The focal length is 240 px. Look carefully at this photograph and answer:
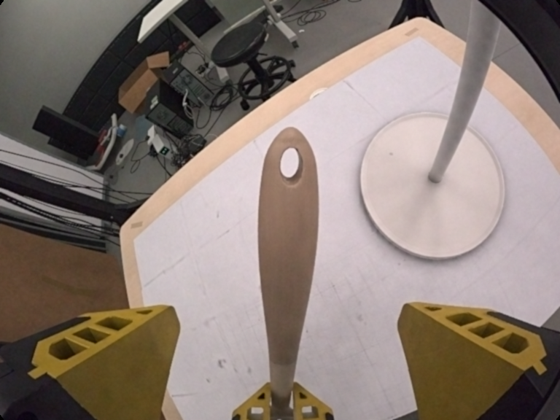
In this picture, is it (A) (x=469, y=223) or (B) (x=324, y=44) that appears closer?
(A) (x=469, y=223)

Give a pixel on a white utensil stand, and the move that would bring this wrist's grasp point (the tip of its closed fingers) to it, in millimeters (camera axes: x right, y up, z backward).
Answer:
(456, 185), offset (222, 76, -161)

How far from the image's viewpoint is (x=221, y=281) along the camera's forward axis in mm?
375

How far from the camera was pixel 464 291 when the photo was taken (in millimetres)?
221

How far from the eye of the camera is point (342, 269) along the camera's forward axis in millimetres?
300

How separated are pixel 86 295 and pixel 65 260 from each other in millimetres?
313

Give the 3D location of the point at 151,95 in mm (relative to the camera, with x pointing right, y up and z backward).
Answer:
(-908, 810, -1383)

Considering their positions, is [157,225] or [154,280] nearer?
[154,280]

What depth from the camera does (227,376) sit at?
321 millimetres

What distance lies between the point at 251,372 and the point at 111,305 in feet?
5.25

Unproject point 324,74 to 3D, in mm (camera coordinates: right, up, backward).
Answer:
(92, 278, -429)

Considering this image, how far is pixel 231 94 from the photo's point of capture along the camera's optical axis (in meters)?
1.48

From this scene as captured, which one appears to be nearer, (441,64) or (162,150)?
(441,64)

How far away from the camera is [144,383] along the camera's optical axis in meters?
0.06

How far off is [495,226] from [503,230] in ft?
0.05

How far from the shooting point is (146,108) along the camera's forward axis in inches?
53.28

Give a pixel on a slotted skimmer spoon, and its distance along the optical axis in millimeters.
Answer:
(288, 230), 89 millimeters

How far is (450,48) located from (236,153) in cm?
49.9

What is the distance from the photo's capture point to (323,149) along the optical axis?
360 millimetres
